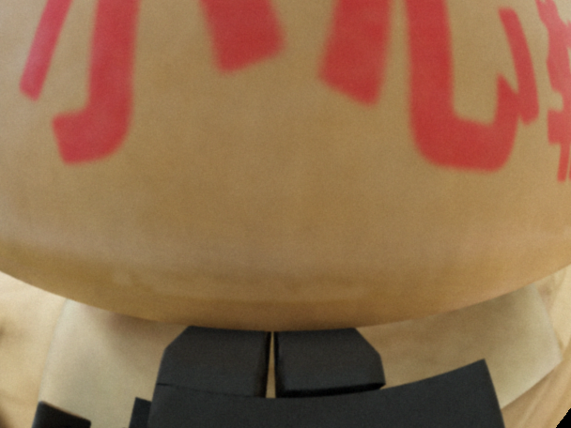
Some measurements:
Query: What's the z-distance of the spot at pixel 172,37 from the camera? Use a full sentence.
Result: In this image, the depth of the spot at pixel 172,37 is roughly 0.029m.
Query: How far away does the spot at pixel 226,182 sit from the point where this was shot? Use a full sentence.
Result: From the viewpoint of this photo, the spot at pixel 226,182 is 0.038m away.
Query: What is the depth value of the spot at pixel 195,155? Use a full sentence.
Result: The z-distance from the camera to the spot at pixel 195,155 is 0.036m.
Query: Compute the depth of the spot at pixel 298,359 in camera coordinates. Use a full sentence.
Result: The spot at pixel 298,359 has a depth from the camera of 0.042m.
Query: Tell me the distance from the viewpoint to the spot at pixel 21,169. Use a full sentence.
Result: The range from the camera to the spot at pixel 21,169 is 0.034m.
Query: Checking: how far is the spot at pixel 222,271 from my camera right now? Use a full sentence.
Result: The distance from the camera to the spot at pixel 222,271 is 0.043m.
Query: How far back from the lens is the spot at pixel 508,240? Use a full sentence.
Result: The camera sees the spot at pixel 508,240 at a depth of 0.047m.
